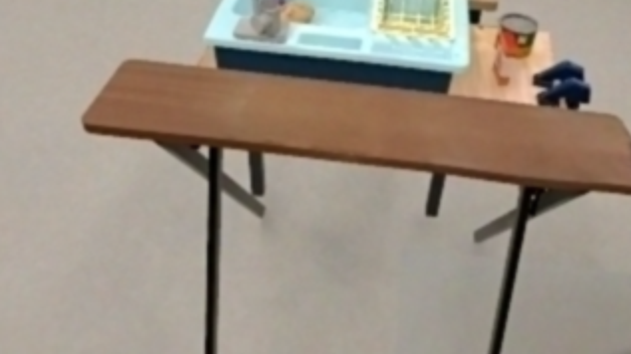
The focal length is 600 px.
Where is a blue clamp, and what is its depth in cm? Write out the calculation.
Location: (560, 90)
Edges: (537, 93), (591, 93)
Size in the image = 591 − 537 = 54 px
Actual size ≈ 8.1 cm
Distance from the camera = focal length × actual size / size in the image = 600 × 8.1 / 54 = 90.0 cm
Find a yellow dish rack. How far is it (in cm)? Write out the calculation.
Location: (385, 30)
Edges: (374, 7), (453, 14)
Size in the image = √((453 − 374)² + (14 − 7)²) = 79 px
Actual size ≈ 12.6 cm
Distance from the camera = focal length × actual size / size in the image = 600 × 12.6 / 79 = 95.7 cm
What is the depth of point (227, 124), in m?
0.693
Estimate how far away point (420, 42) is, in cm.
85.2
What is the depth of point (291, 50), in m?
0.853
